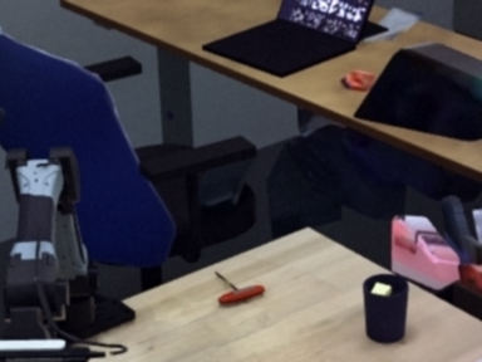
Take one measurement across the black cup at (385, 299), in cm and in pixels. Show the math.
Actual span ~ 11.3 cm
Opposite edges: (385, 274), (385, 344)
Apparent span = 344 - 274 = 70 px
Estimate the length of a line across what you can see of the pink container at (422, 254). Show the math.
Actual span ~ 13.1 cm
Opposite edges: (425, 217), (425, 285)
Apparent span = 285 - 217 = 68 px
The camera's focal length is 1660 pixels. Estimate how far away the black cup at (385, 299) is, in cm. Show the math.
Distance from the camera = focal length * actual span / apparent span = 1660 * 11.3 / 70 = 268.0 cm
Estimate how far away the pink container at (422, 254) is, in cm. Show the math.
Distance from the camera = focal length * actual span / apparent span = 1660 * 13.1 / 68 = 319.8 cm
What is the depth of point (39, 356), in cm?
210.1
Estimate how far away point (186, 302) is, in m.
2.82
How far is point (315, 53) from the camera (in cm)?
394.9
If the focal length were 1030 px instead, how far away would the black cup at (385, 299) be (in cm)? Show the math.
Distance from the camera = focal length * actual span / apparent span = 1030 * 11.3 / 70 = 166.3 cm
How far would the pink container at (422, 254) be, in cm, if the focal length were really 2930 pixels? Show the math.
Distance from the camera = focal length * actual span / apparent span = 2930 * 13.1 / 68 = 564.5 cm
